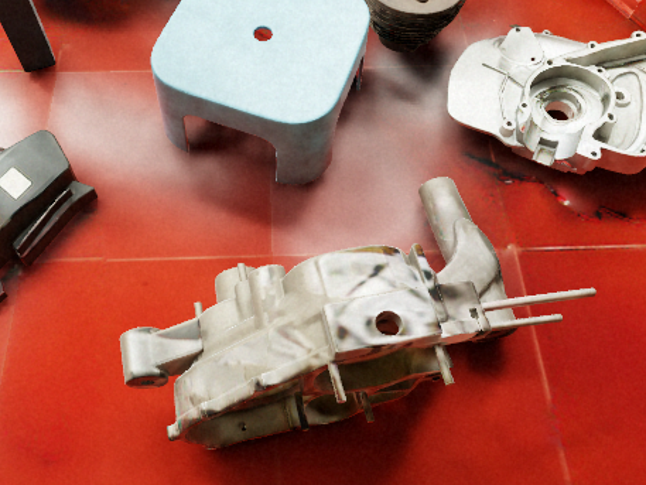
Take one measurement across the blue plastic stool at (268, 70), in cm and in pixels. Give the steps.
Physical size ≈ 24.0 cm
Endpoints: (161, 34), (346, 96)
Size in pixels = √((346 − 161)² + (96 − 34)²) = 195 px
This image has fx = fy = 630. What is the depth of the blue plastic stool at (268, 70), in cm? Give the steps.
Depth = focal length × physical size ÷ size in pixels = 630 × 24.0 ÷ 195 = 77.5 cm
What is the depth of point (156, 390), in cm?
68.6
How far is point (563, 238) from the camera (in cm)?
78.6
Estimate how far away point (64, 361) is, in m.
0.70
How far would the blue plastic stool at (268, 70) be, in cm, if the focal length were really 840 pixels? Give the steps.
Depth = focal length × physical size ÷ size in pixels = 840 × 24.0 ÷ 195 = 103.4 cm
